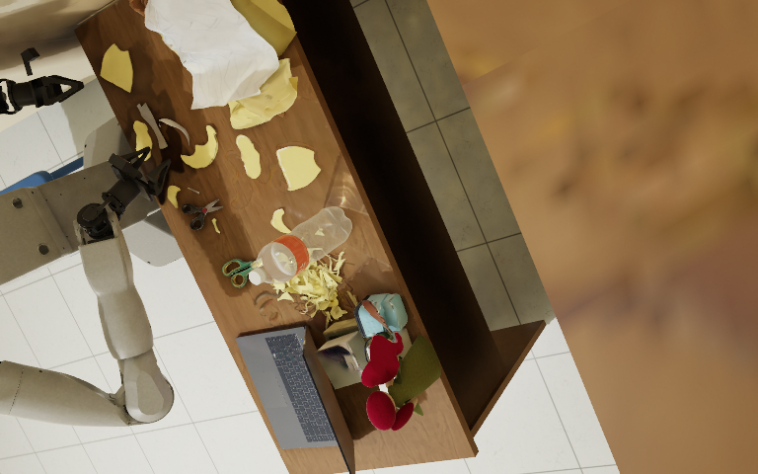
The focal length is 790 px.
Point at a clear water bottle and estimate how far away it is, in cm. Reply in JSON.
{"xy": [307, 236], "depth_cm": 163.6}
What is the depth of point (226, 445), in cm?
330.0
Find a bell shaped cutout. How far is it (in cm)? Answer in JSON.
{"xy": [289, 160], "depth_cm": 179.6}
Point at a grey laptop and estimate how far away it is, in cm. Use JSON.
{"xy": [291, 368], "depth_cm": 200.4}
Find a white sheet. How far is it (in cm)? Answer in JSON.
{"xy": [223, 71], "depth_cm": 171.6}
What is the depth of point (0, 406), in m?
1.704
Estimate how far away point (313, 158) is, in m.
1.764
